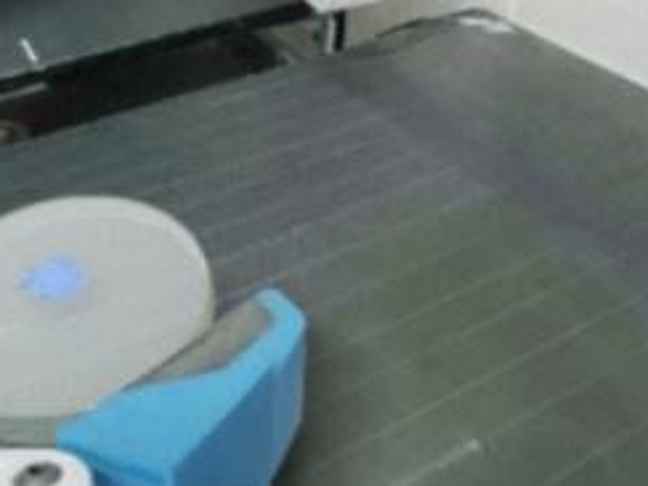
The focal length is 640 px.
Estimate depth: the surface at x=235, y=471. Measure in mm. 120
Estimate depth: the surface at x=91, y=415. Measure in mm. 110
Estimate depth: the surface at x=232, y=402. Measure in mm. 120
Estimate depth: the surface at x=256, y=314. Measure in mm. 165
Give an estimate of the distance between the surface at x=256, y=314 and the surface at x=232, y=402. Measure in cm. 4.6
